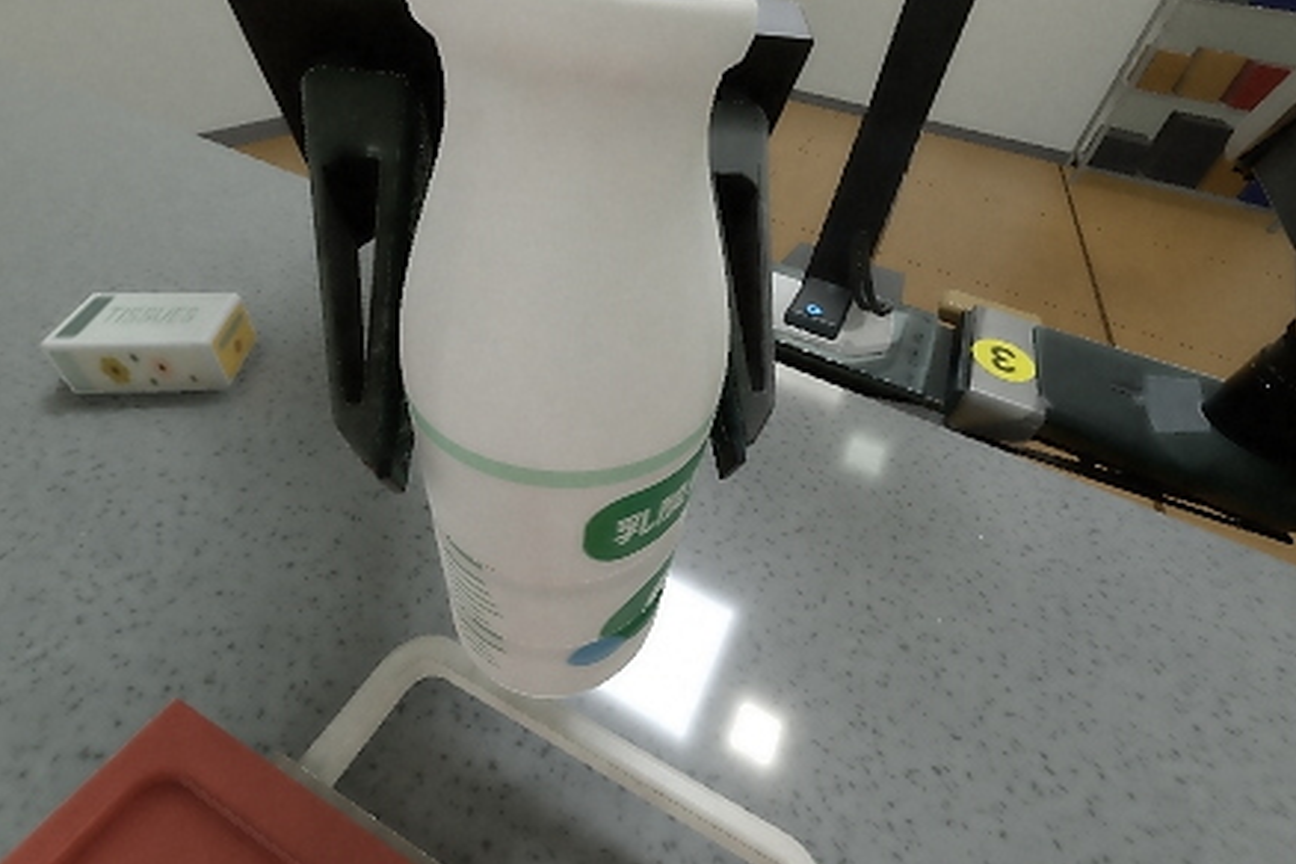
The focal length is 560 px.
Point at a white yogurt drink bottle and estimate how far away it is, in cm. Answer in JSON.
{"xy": [569, 371], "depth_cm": 6.5}
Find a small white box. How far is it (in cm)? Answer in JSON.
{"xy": [149, 347], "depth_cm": 29.6}
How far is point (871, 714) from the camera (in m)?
0.228
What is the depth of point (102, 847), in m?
0.119
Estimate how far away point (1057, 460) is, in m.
0.426
